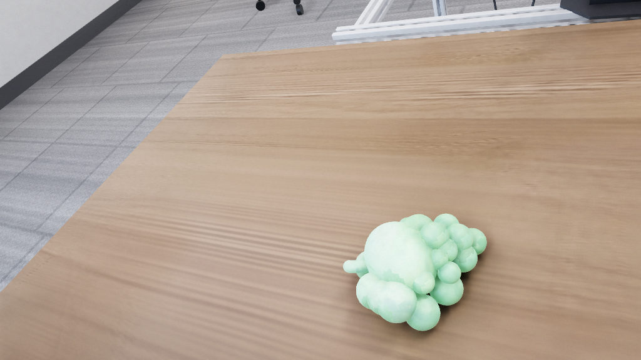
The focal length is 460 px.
Tell me how far into the scene the point at (313, 102) sits, measured from the camera. Give it in inches. Just the number.

17.2

How much deeper does the point at (347, 280) sit in the image than the green toy grapes at (438, 252), in inches? Just the number.

1.6

More than 10 inches between the camera and the point at (276, 66)? Yes or no?

yes

Determine whether the point at (253, 62) is positioned farther from the camera than the point at (145, 248). Yes or no?

yes

How far from the camera would you say the point at (14, 327) is, in inches? Just the number.

13.4

